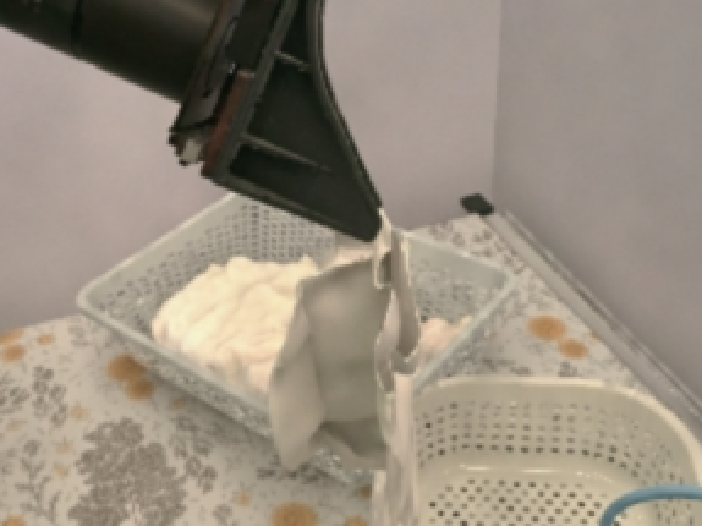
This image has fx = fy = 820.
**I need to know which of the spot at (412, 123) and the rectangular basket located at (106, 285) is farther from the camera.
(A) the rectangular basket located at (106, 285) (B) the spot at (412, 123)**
(B) the spot at (412, 123)

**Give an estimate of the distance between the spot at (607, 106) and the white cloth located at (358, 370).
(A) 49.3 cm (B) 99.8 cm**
(A) 49.3 cm

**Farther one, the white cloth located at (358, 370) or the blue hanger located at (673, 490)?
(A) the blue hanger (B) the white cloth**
(B) the white cloth

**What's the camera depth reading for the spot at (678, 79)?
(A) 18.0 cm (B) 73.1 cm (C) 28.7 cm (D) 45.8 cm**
(B) 73.1 cm

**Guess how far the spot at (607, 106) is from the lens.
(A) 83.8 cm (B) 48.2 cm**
(A) 83.8 cm

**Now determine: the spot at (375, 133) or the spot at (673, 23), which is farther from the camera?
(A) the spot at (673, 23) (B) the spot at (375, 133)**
(B) the spot at (375, 133)

